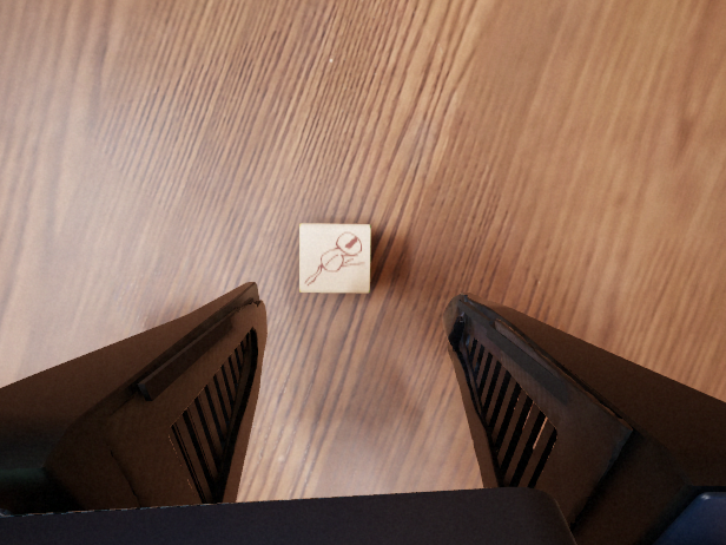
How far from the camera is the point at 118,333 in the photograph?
0.602ft

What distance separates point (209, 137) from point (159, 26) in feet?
0.183

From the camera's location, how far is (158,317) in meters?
0.184

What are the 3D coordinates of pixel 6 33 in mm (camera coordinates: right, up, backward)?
(-168, 112, -171)

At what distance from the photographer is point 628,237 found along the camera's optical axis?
19.4 cm

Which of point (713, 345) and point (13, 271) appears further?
point (713, 345)

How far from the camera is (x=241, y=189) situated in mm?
182

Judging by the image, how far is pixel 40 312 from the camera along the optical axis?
0.592ft

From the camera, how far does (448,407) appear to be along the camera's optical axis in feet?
0.642

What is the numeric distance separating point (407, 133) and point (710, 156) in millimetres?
159

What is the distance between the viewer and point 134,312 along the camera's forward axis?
18.3 centimetres

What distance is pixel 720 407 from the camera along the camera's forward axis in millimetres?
49

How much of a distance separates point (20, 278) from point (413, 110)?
0.692 ft

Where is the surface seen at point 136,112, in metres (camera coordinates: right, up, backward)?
(-0.110, 0.077, -0.176)

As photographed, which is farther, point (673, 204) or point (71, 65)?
point (673, 204)

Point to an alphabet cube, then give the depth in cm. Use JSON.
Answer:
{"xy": [324, 258], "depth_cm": 15.6}

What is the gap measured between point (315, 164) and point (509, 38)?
0.378ft
